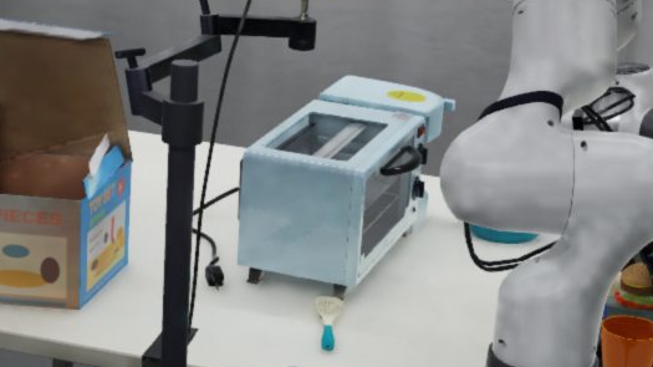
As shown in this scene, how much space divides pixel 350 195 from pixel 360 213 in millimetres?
28

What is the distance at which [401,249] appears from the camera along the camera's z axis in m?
2.655

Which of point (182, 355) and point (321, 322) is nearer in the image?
point (182, 355)

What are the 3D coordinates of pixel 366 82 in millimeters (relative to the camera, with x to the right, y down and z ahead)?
(65, -164, 2780)

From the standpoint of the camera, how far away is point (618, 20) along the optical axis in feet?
6.762

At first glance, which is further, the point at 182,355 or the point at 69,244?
the point at 69,244

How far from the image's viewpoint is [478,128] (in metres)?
1.749

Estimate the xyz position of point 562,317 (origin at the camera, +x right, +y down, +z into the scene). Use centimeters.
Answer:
(24.4, 13.9, 175.8)

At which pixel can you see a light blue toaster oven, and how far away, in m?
(320, 192), 2.398 m

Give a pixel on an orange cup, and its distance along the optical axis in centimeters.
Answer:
(628, 341), 217.6 centimeters

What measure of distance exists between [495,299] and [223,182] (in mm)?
618

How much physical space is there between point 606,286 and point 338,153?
93.8cm

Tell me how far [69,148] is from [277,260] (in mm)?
345

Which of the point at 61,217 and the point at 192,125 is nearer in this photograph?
the point at 192,125

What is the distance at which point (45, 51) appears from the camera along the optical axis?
242.1cm

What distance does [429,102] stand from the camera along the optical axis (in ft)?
8.879

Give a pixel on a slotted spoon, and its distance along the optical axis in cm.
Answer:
(333, 307), 240.2 cm

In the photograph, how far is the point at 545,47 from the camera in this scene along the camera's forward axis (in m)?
1.771

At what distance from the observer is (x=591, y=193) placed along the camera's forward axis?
1.718 metres

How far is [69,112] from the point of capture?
245.0 cm

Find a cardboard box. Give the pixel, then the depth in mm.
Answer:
(40, 250), 2319 mm
